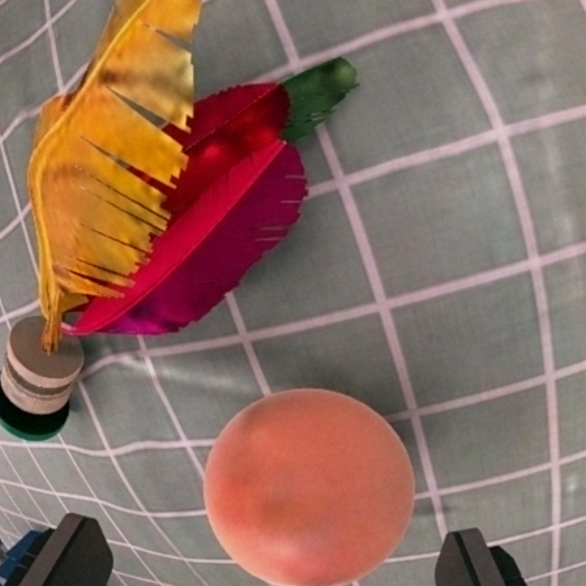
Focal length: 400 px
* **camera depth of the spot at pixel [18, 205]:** 14.9 centimeters
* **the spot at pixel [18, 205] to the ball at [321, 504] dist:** 17.1 centimeters
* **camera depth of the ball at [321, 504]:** 8.0 centimeters
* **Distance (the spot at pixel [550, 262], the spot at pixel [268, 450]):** 9.4 centimeters
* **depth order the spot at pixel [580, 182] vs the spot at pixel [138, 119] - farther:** the spot at pixel [580, 182]
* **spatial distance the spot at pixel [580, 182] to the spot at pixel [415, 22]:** 6.7 centimeters
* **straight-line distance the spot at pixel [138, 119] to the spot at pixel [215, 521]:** 9.5 centimeters
